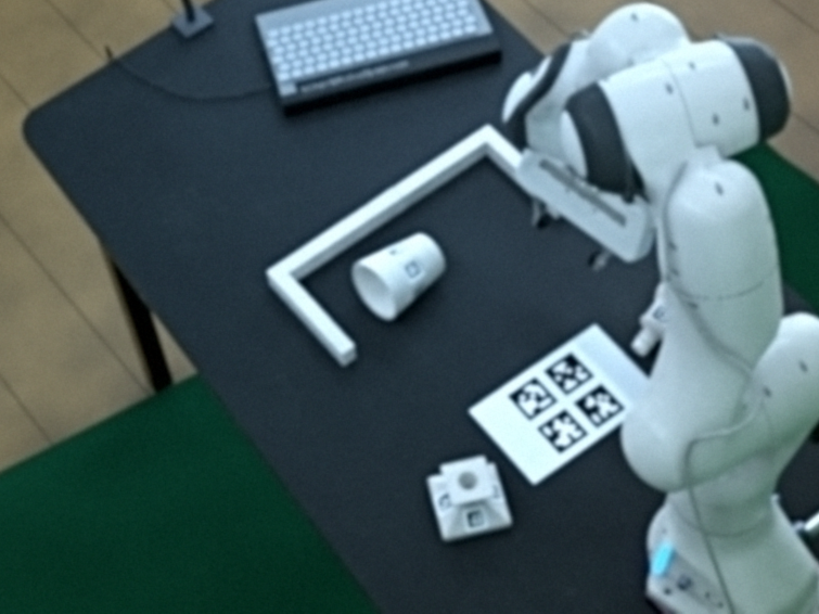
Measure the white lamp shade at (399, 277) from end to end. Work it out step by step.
Physical span ≈ 12.2 cm
Opposite edges: (362, 296), (442, 256)
Apparent span = √((442 - 362)² + (296 - 256)²) = 89 px
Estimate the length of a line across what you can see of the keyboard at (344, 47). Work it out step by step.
Physical span ≈ 33.5 cm
Opposite edges: (269, 67), (484, 11)
Apparent span = √((484 - 269)² + (67 - 11)²) = 222 px
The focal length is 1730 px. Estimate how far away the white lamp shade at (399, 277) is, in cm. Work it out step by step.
Distance from the camera = focal length · physical span / apparent span = 1730 · 12.2 / 89 = 237.1 cm
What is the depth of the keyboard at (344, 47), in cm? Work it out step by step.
Distance from the camera = focal length · physical span / apparent span = 1730 · 33.5 / 222 = 261.1 cm
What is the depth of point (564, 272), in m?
2.33
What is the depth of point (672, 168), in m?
1.61
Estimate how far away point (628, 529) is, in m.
2.10
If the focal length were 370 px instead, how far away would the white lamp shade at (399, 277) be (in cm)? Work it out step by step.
Distance from the camera = focal length · physical span / apparent span = 370 · 12.2 / 89 = 50.7 cm
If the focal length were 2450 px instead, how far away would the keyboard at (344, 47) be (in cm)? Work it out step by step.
Distance from the camera = focal length · physical span / apparent span = 2450 · 33.5 / 222 = 369.7 cm
